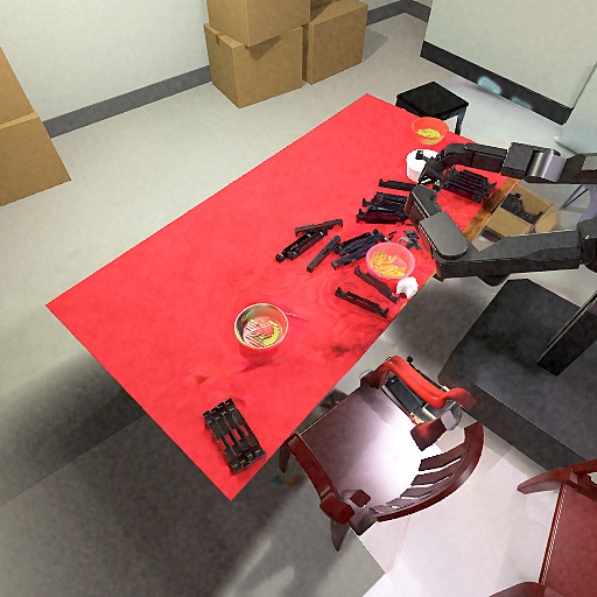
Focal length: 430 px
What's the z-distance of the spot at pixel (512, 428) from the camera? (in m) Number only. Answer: 1.59
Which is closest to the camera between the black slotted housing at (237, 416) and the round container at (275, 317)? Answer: black slotted housing
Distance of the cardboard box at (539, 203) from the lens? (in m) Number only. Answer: 2.32
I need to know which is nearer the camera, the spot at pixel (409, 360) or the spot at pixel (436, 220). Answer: spot at pixel (436, 220)
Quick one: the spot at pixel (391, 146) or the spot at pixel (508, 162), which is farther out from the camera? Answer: spot at pixel (391, 146)
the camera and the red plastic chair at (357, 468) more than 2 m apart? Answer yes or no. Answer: no
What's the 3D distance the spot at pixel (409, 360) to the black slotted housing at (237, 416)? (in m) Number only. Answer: 0.80
